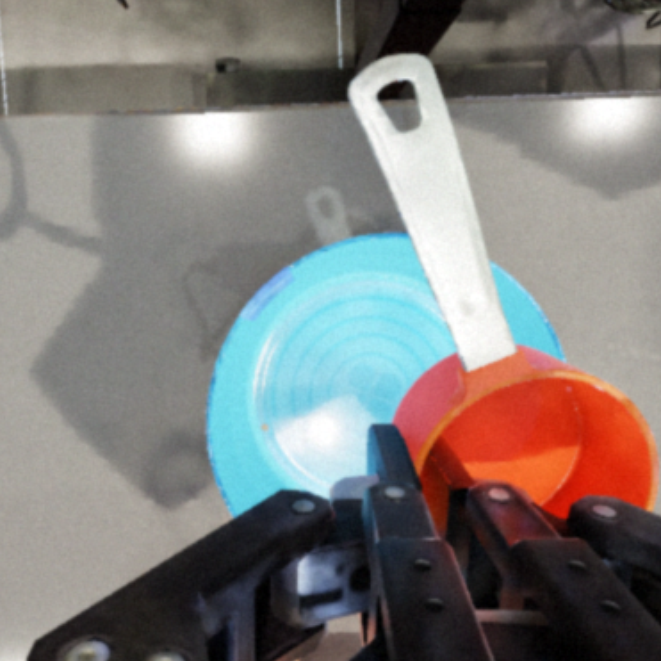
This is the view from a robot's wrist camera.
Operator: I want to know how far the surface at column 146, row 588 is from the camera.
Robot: It's roughly 8.9 cm from the lens.
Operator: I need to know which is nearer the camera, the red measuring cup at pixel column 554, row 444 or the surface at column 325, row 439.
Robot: Pretty sure it's the red measuring cup at pixel column 554, row 444.
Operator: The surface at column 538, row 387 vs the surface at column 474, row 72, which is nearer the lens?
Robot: The surface at column 538, row 387.
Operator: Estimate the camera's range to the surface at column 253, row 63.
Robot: I'd say 110.9 cm.
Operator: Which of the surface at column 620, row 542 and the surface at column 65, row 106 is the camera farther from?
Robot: Looks like the surface at column 65, row 106.
